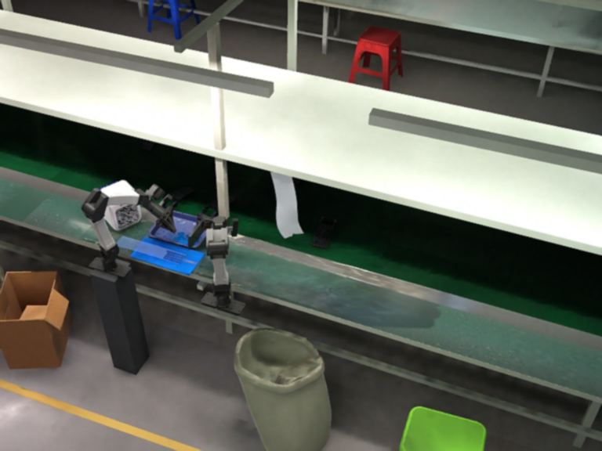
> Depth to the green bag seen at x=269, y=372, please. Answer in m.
3.55 m
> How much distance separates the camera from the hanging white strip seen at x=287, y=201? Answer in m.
3.42 m
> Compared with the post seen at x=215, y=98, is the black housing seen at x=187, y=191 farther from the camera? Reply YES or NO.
YES
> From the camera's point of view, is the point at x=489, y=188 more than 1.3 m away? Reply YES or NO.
YES
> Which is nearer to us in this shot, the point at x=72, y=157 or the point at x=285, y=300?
The point at x=285, y=300
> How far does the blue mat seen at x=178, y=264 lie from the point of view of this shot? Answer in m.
3.51 m
